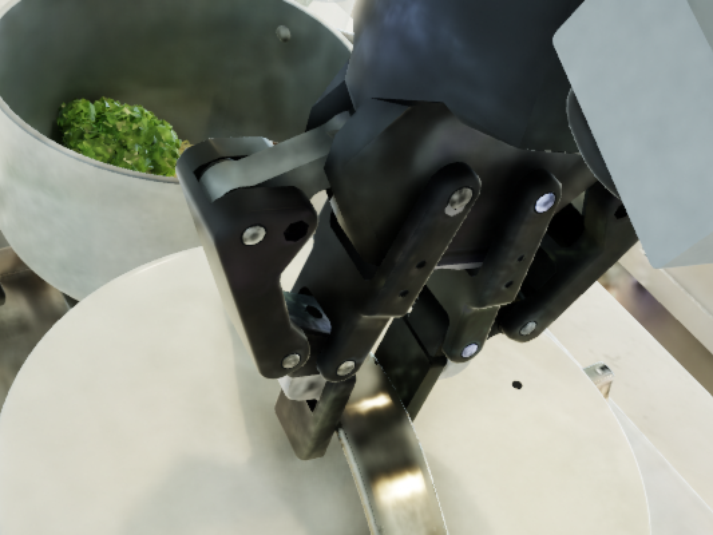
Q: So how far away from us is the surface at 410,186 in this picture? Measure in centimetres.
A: 22.4 cm
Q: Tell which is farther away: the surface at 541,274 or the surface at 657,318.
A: the surface at 657,318
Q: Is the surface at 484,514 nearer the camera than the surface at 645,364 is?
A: yes
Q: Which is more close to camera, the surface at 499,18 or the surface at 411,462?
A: the surface at 499,18
